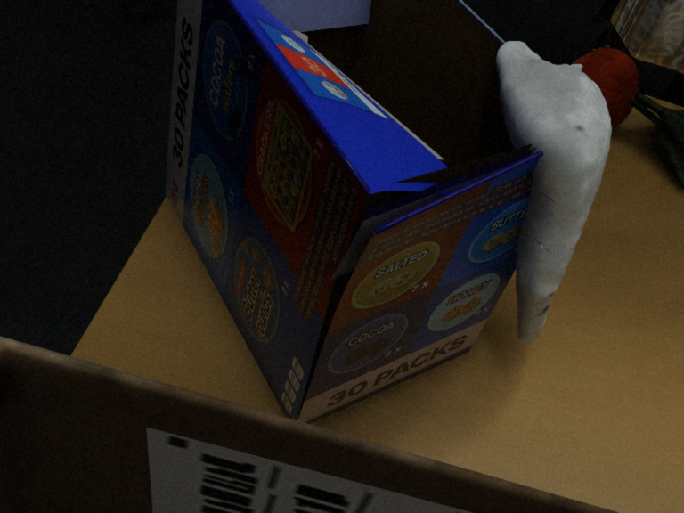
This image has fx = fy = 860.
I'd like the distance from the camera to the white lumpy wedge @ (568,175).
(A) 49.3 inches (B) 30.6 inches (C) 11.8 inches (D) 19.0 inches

(D)

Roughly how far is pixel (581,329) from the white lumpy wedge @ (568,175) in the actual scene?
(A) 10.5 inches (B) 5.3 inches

(A)

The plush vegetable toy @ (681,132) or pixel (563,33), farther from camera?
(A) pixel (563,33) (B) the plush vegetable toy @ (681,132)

(A)

